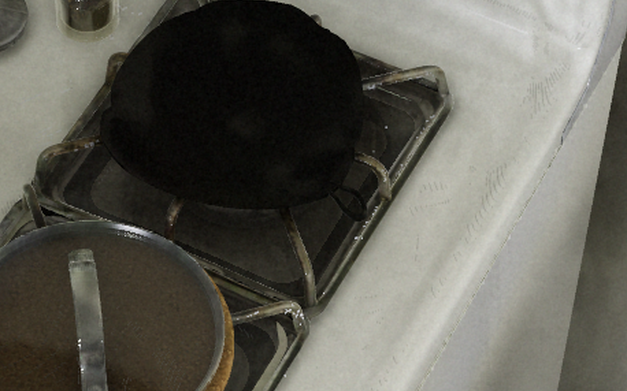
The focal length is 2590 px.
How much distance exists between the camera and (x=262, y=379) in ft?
5.40

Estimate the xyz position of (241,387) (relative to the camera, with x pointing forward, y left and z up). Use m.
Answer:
(1.664, 0.046, -0.124)

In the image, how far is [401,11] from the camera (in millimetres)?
1839

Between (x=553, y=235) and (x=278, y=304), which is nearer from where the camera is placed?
(x=278, y=304)

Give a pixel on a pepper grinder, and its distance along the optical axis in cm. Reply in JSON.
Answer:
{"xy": [89, 4], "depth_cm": 179.1}

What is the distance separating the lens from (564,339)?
2170 millimetres

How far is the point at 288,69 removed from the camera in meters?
1.75

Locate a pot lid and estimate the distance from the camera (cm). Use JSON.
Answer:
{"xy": [54, 369], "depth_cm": 156.9}

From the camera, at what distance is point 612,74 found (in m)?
1.89

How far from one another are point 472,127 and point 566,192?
0.14 meters

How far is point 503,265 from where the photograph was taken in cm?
177.9

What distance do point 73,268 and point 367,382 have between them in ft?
0.66

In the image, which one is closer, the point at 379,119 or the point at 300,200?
the point at 300,200

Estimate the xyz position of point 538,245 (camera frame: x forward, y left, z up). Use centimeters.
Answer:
(187.7, -16.3, -3.6)

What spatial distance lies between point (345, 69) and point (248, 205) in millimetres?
136

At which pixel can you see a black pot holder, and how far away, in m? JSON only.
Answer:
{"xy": [192, 122], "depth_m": 1.717}

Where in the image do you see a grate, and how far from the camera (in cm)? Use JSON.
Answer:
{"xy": [440, 75], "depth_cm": 177.0}

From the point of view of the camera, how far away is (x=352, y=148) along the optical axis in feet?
5.56

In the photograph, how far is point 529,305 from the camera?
76.37 inches

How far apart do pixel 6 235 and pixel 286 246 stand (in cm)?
18.6
